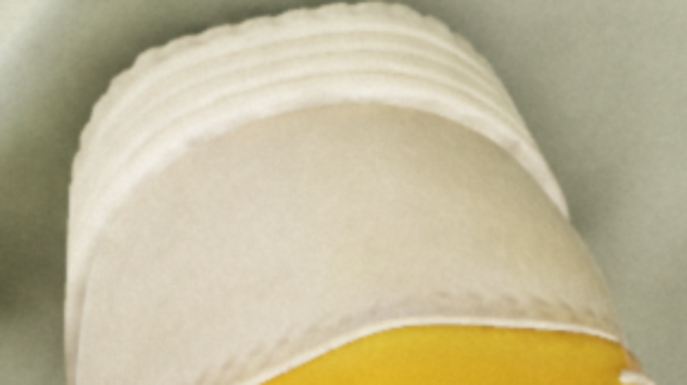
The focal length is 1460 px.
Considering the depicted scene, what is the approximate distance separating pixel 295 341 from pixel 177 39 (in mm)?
48

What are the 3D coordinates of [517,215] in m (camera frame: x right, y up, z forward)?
(0.016, -0.002, 0.139)

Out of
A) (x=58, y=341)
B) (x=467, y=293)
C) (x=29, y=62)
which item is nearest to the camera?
(x=467, y=293)

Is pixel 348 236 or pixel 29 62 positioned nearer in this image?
pixel 348 236

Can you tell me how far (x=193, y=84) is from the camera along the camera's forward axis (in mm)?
153

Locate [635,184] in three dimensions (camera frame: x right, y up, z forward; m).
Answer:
(0.038, 0.001, 0.191)

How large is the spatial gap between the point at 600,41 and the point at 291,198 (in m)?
0.060

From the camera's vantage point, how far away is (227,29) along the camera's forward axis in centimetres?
15.9

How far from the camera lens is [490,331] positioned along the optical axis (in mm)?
127

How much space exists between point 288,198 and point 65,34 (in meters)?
0.039

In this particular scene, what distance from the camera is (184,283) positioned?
0.440 feet

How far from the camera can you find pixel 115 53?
163 mm

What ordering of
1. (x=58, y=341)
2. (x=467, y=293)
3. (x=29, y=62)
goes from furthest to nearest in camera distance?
(x=58, y=341), (x=29, y=62), (x=467, y=293)

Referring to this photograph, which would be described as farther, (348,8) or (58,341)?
(58,341)

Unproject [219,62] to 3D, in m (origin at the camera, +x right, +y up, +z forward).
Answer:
(-0.013, 0.014, 0.153)

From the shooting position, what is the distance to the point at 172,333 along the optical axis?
0.434ft

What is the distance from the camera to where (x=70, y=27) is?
159mm

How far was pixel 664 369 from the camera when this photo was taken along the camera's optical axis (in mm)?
209

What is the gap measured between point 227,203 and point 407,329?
23 millimetres

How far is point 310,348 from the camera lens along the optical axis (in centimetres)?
12.5

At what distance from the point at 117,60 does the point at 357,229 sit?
46 millimetres
